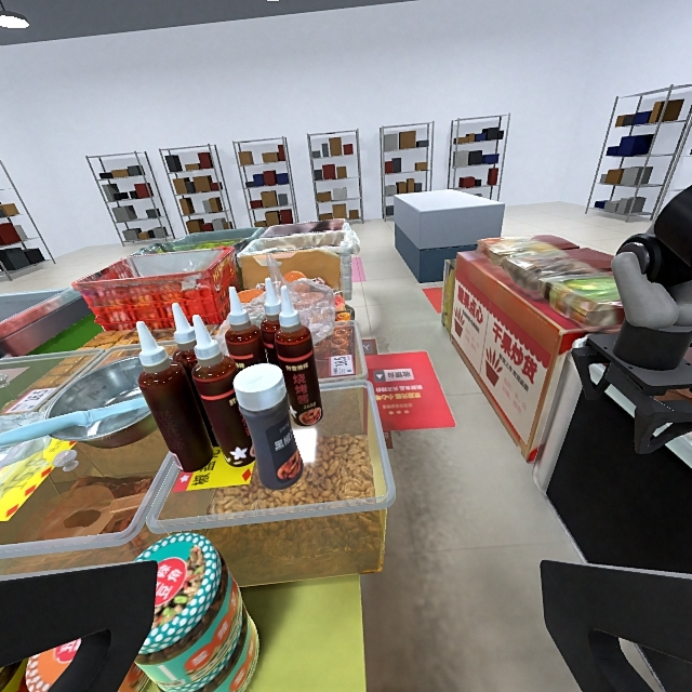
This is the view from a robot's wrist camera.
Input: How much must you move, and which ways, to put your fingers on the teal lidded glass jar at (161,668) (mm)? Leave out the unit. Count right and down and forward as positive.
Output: (-166, 198, 248)
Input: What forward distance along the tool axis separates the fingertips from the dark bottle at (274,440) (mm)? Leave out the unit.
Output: 292
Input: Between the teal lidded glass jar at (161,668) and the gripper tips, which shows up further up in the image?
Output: the gripper tips
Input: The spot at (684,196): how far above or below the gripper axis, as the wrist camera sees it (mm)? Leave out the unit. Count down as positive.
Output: -212
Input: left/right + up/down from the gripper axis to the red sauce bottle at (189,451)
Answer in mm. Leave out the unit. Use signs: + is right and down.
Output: (-202, 27)
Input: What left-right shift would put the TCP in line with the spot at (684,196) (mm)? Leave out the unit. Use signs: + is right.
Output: 287
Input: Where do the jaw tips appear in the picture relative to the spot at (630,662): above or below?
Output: above
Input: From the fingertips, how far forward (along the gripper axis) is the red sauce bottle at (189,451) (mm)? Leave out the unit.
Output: 350
